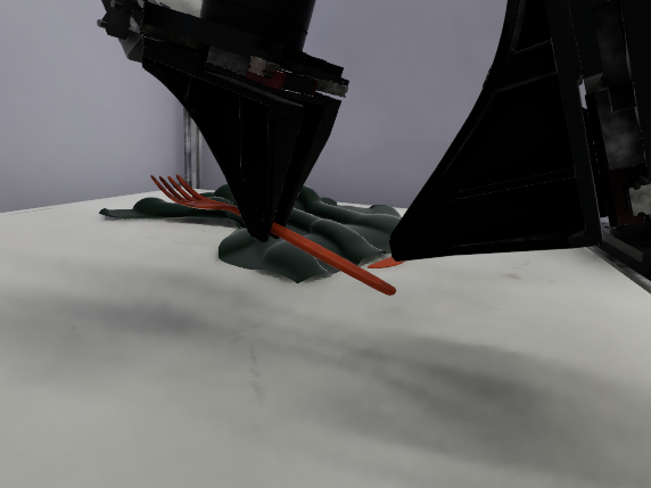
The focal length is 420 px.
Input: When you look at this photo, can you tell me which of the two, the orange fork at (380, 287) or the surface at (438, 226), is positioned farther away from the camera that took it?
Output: orange fork at (380, 287)
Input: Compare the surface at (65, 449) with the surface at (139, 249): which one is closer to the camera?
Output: surface at (65, 449)
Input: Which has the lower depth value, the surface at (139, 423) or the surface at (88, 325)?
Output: surface at (139, 423)
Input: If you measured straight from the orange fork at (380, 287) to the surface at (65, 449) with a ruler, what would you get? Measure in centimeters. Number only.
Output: 14.4
